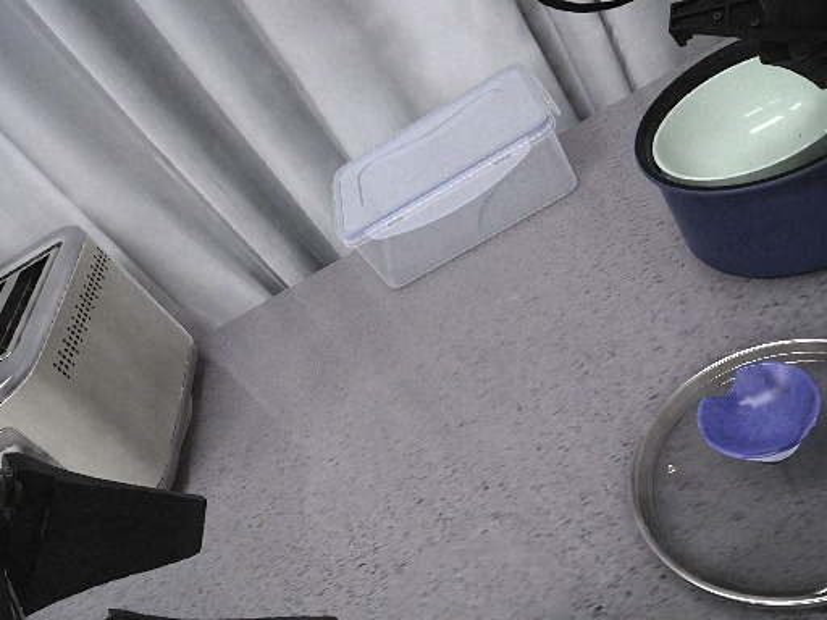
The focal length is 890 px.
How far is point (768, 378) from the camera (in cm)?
46.1
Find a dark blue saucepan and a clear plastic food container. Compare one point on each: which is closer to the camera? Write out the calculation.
Dark blue saucepan: pixel (787, 226), depth ≈ 53.3 cm
Clear plastic food container: pixel (444, 241), depth ≈ 77.0 cm
Comparison: 53.3 < 77.0
Answer: dark blue saucepan
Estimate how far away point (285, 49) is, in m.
0.792
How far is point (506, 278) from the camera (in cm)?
72.4
